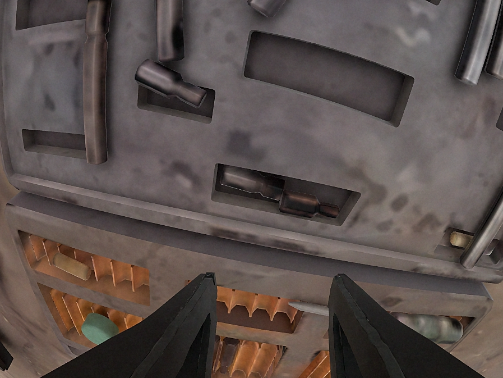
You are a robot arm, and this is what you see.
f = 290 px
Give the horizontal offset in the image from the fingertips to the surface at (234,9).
left: 1.5 centimeters
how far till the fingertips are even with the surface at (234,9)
4.4 centimeters
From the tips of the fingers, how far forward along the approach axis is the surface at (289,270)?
3.3 centimeters
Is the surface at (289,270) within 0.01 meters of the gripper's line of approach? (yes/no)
no
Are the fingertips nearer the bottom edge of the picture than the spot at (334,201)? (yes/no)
yes
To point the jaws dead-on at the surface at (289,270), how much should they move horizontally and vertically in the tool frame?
right: 0.7 centimeters, down: 2.1 centimeters
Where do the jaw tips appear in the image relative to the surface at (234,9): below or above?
below
